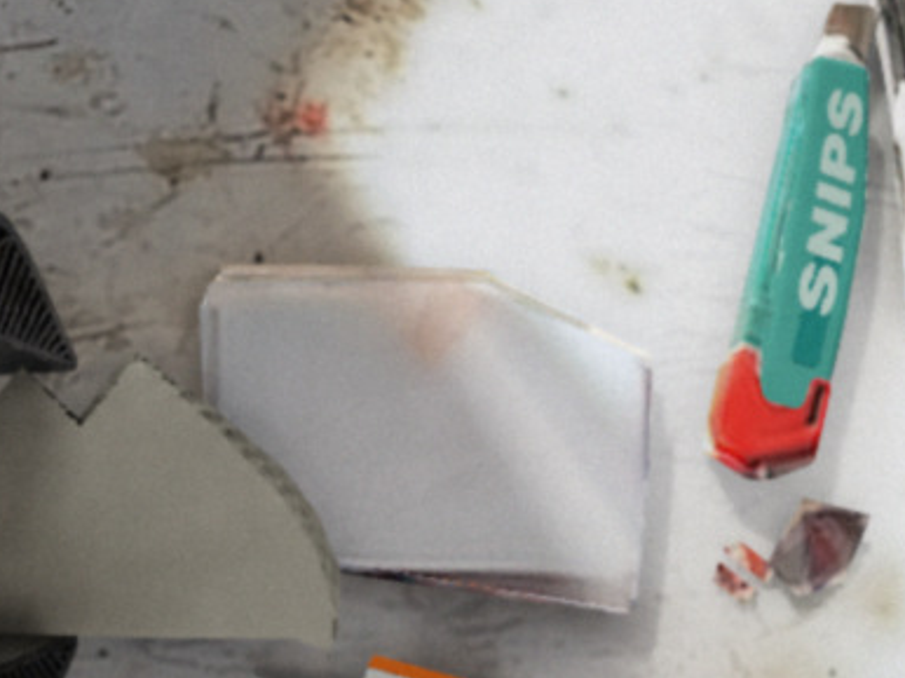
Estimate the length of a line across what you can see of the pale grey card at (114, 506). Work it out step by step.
Actual span ≈ 5.3 cm
Edges: (110, 635), (118, 382)
Span in the image = √((118 − 110)² + (635 − 382)²) = 253 px
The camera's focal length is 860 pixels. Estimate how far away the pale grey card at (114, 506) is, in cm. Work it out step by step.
Depth = focal length × actual span ÷ span in the image = 860 × 5.3 ÷ 253 = 18.0 cm
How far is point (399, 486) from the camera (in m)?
0.20
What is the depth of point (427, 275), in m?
0.21
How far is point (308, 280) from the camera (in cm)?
20.9
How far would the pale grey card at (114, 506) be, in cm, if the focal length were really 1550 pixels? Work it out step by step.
Depth = focal length × actual span ÷ span in the image = 1550 × 5.3 ÷ 253 = 32.5 cm
